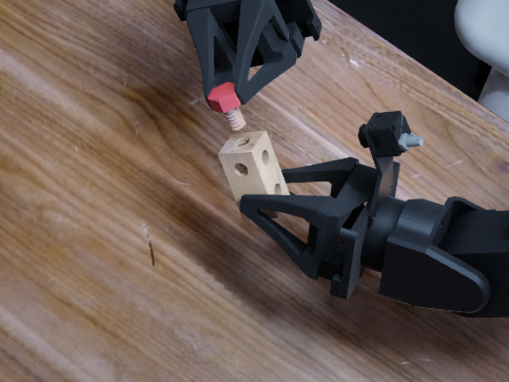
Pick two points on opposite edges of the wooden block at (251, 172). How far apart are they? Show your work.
Physical span ≈ 4.1 cm
Opposite edges: (228, 181), (278, 162)
Span in the image = √((278 - 228)² + (181 - 162)²) = 53 px
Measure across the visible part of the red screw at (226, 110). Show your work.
Physical span ≈ 3.7 cm
Opposite edges: (218, 85), (234, 130)
Span in the image = √((234 - 218)² + (130 - 85)²) = 48 px
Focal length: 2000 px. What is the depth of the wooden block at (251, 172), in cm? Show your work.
Distance from the camera = focal length × physical span / span in the image = 2000 × 4.1 / 53 = 154.7 cm
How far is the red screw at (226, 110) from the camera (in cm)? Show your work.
Distance from the camera = focal length × physical span / span in the image = 2000 × 3.7 / 48 = 154.2 cm
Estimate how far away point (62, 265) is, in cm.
161.7
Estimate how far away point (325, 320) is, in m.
1.590
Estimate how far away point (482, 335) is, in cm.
158.2
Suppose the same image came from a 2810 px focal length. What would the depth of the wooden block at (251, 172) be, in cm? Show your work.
Distance from the camera = focal length × physical span / span in the image = 2810 × 4.1 / 53 = 217.4 cm
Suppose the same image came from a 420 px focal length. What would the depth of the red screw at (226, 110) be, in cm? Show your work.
Distance from the camera = focal length × physical span / span in the image = 420 × 3.7 / 48 = 32.4 cm
